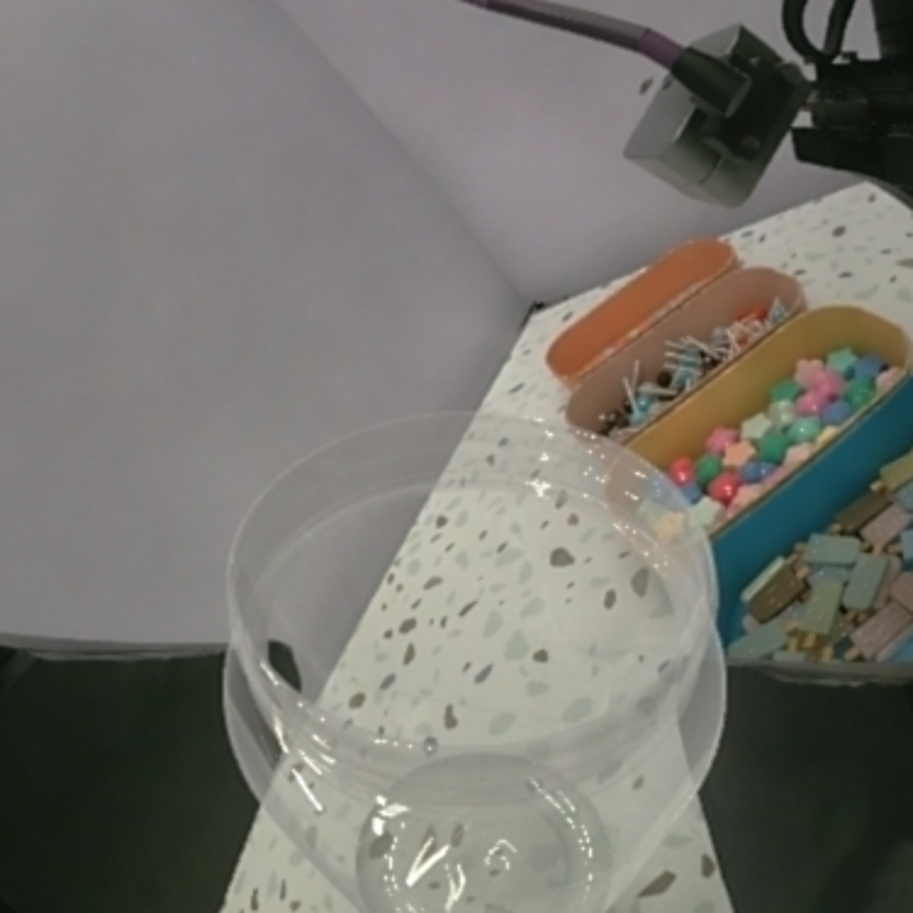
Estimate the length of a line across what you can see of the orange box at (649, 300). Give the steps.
True size ≈ 19.4 cm
Edge pixels: (552, 372), (728, 243)
Apparent size = √((728 - 552)² + (372 - 243)²) = 218 px
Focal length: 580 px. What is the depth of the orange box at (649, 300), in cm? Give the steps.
Depth = focal length · true size / apparent size = 580 · 19.4 / 218 = 51.6 cm
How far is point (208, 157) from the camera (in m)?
0.488
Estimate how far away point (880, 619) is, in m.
0.198
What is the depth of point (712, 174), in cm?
12.1
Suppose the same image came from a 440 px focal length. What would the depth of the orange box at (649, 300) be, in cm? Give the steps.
Depth = focal length · true size / apparent size = 440 · 19.4 / 218 = 39.2 cm
